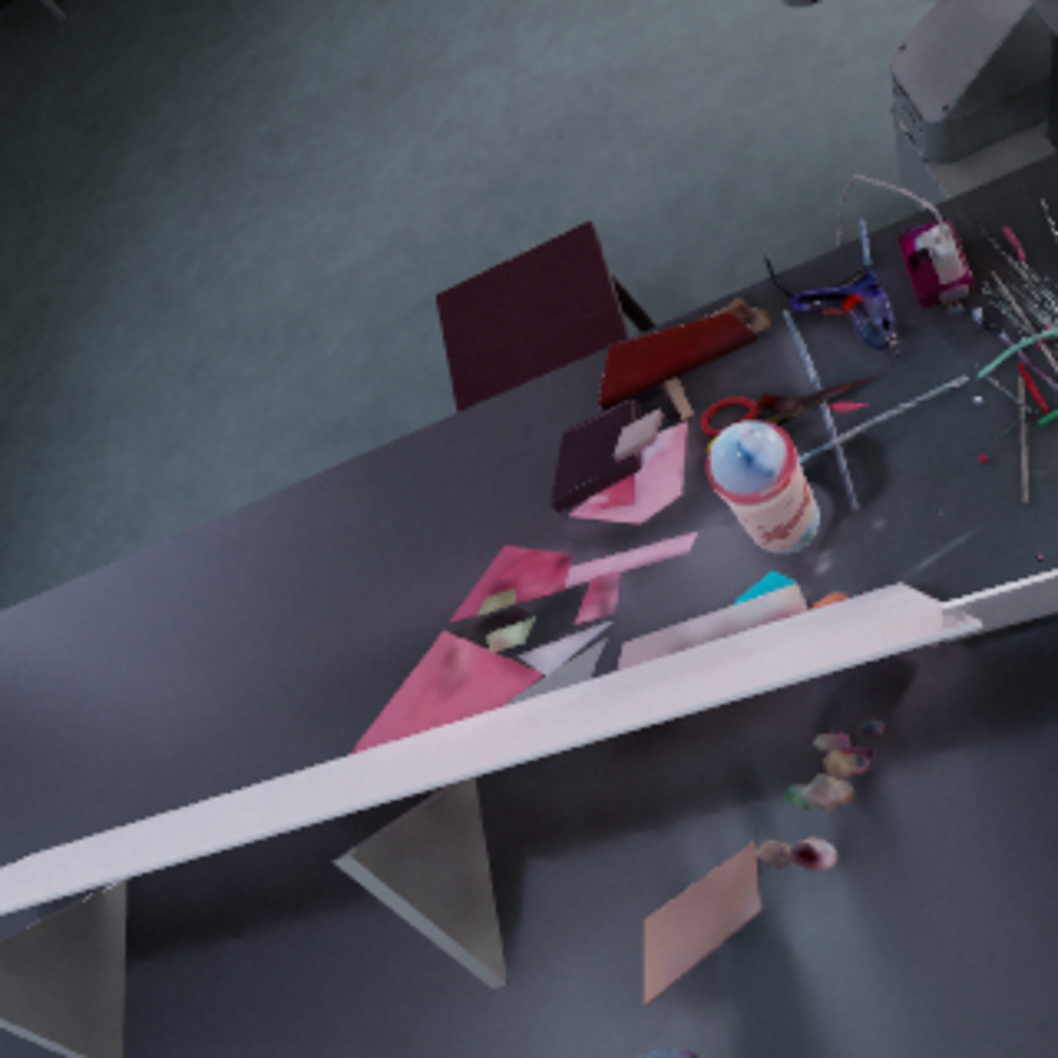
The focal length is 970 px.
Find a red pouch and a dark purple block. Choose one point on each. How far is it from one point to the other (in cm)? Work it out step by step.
Red pouch: pixel (619, 381), depth ~ 129.5 cm
Dark purple block: pixel (613, 447), depth ~ 124.5 cm
Difference across the image ~ 9.4 cm
Depth difference = 129.5 - 124.5 = 5.0 cm
Straight-line distance = sqrt(difference across the image**2 + depth difference**2) = sqrt(9.4**2 + 5.0**2) = 10.6 cm
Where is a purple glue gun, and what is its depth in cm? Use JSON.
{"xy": [861, 299], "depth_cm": 118.7}
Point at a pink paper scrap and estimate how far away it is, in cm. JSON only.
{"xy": [524, 573], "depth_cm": 126.4}
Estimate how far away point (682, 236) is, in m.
2.303
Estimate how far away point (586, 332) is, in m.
1.727
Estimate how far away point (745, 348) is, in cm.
126.1
